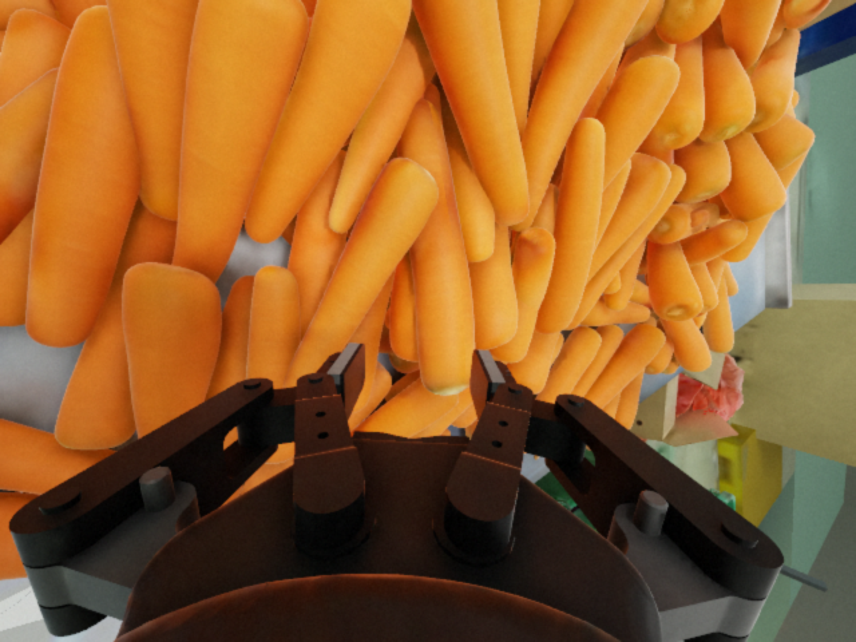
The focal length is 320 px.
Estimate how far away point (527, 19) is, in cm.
18.7
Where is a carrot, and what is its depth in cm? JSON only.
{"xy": [257, 34], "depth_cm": 13.6}
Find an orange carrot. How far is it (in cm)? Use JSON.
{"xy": [432, 288], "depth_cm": 21.2}
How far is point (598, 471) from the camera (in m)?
0.086
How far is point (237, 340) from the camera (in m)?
0.222
